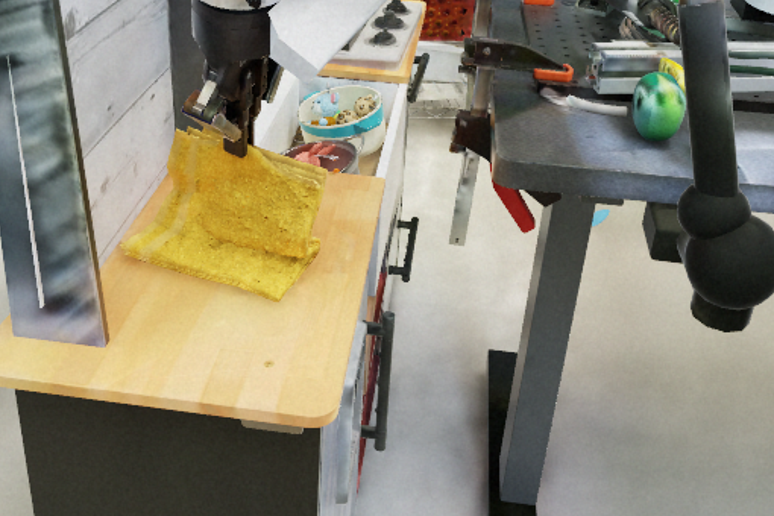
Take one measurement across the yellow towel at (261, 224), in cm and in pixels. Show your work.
Actual size ≈ 16.1 cm
Edges: (170, 193), (319, 244)
Size in the image = √((319 − 170)² + (244 − 193)²) = 157 px
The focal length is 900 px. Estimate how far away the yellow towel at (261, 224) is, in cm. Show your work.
Depth = focal length × actual size / size in the image = 900 × 16.1 / 157 = 92.3 cm
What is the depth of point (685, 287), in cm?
189.0
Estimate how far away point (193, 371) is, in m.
0.725
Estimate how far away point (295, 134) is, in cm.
136.2
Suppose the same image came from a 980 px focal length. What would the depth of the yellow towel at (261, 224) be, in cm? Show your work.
Depth = focal length × actual size / size in the image = 980 × 16.1 / 157 = 100.5 cm
